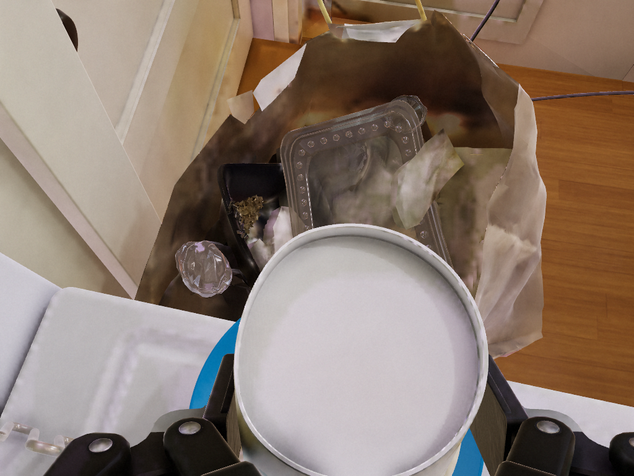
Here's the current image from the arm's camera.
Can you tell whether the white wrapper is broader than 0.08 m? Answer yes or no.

No.

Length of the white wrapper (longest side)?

0.085 m.

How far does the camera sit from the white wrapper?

0.523 m.

